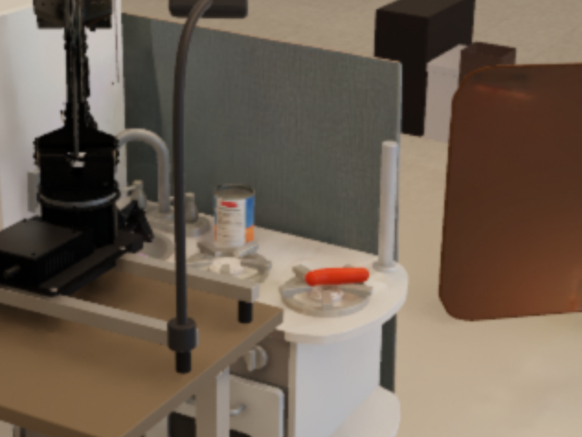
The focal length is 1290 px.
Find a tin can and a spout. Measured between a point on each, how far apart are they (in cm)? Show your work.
Tin can: pixel (234, 234), depth ≈ 204.8 cm
Spout: pixel (160, 145), depth ≈ 206.1 cm
Gap across the image ≈ 18.4 cm
Depth gap = 206.1 − 204.8 = 1.3 cm
Total distance = √(gap across the image² + depth gap²) = √(18.4² + 1.3²) = 18.4 cm
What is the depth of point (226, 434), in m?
1.562
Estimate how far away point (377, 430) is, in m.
2.016
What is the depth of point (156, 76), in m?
2.165
